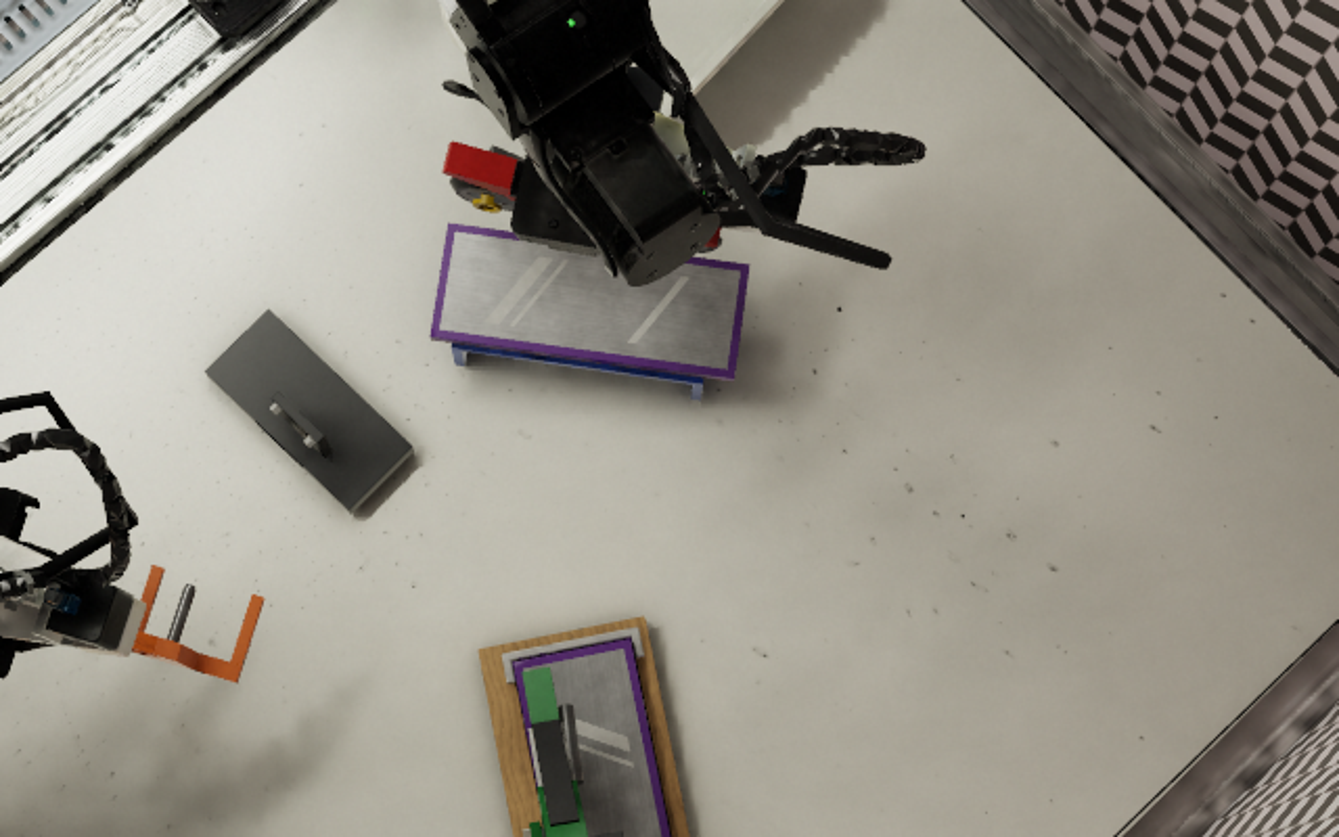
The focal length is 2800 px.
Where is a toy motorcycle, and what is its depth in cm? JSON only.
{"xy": [484, 172], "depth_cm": 155.4}
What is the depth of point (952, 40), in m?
1.741
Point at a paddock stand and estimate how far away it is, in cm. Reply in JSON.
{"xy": [160, 647], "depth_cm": 153.0}
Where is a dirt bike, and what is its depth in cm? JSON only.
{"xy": [555, 804], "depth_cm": 151.7}
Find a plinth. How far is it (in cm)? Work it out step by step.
Pixel: (293, 398)
Opposite edges: (236, 341), (382, 481)
Apparent size = √((382 − 236)² + (481 − 341)²) = 202 px
Actual size ≈ 12.3 cm
Depth = focal length × actual size / apparent size = 2800 × 12.3 / 202 = 170.5 cm
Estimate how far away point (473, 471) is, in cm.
167.8
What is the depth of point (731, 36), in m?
1.732
